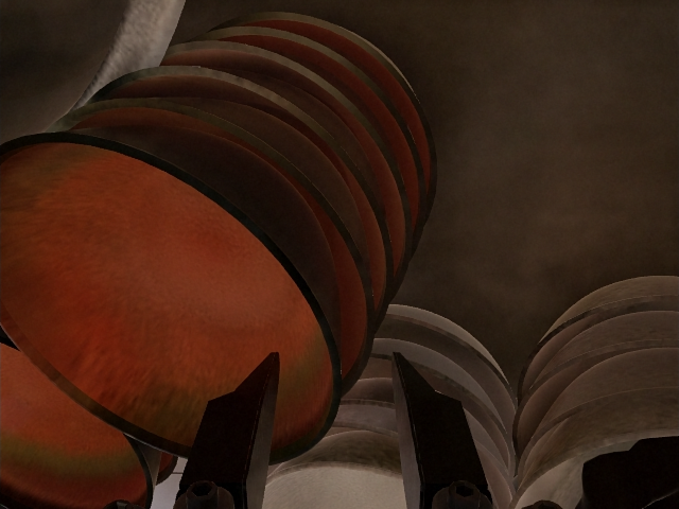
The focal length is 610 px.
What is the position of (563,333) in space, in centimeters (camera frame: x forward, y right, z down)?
(30.1, 11.1, 3.9)

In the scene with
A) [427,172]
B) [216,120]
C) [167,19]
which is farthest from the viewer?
[427,172]

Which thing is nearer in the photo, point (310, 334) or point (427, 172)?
point (310, 334)

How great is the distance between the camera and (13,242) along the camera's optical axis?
19.3 cm

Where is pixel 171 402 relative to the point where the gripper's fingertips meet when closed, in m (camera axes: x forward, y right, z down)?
(0.054, -0.060, 0.025)

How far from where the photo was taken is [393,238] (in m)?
0.23

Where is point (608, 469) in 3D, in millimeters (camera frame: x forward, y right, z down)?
(248, 110, 88)

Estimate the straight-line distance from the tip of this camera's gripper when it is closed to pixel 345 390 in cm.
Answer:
3.2

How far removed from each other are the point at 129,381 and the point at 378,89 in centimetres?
13.7

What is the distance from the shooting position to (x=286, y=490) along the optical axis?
0.966 ft

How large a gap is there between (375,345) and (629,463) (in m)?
0.12

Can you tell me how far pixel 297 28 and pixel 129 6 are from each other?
0.08 m

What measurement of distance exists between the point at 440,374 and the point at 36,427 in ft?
0.65

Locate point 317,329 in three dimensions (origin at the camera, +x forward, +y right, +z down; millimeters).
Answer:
(192, -7, 24)

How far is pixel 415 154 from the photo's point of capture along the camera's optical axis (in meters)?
0.21

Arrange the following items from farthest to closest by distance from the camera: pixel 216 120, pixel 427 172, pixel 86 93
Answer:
pixel 427 172 → pixel 86 93 → pixel 216 120

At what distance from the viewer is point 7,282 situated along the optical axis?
0.20 m

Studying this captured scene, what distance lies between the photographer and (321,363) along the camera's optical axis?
0.19 m

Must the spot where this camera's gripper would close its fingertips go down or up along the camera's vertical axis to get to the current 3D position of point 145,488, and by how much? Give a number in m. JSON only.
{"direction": "down", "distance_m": 0.071}

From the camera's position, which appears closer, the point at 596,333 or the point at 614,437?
the point at 614,437

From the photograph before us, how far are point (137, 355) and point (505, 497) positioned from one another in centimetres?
19.6

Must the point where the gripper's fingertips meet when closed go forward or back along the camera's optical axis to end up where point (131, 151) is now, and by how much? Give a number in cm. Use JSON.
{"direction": "back", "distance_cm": 3.0}

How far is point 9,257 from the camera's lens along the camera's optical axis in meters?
0.19

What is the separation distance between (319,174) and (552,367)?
15.0cm

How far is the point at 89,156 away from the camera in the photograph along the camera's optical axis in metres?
0.18

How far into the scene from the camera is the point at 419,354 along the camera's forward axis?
0.30m

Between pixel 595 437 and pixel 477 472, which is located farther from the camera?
pixel 595 437
